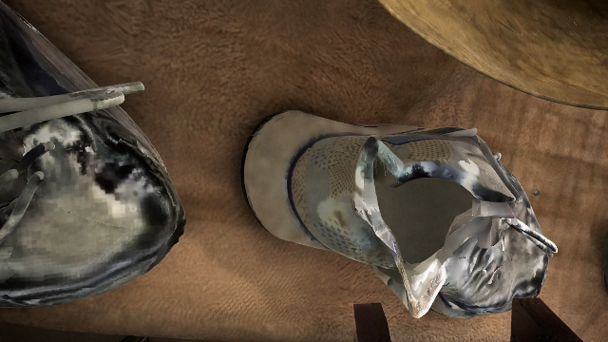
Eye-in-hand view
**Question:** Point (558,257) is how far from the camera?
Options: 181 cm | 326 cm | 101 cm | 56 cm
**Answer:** 56 cm

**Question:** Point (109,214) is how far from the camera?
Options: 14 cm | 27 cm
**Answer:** 27 cm

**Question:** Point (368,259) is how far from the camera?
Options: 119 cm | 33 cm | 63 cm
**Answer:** 33 cm

